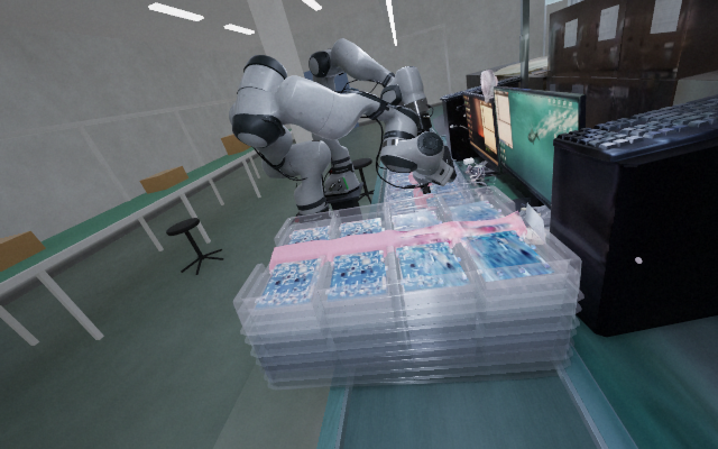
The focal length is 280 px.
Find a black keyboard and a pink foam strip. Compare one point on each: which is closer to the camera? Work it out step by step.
Black keyboard: at (654, 131), depth ≈ 42.9 cm
Pink foam strip: at (411, 239), depth ≈ 60.6 cm
Comparison: 42.9 < 60.6
Answer: black keyboard
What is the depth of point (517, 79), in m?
1.488
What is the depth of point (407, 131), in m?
0.799
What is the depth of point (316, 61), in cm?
122.6
